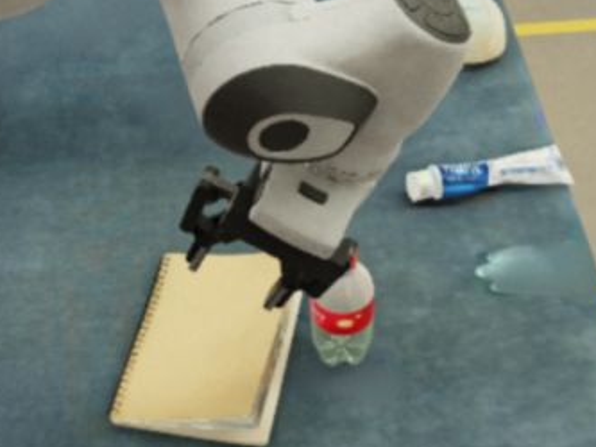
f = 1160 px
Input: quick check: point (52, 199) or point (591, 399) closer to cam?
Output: Point (591, 399)
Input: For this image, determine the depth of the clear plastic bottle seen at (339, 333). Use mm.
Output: Approximately 1055mm
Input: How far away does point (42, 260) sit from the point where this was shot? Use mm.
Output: Approximately 1205mm
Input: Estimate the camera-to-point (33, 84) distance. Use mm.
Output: Approximately 1404mm
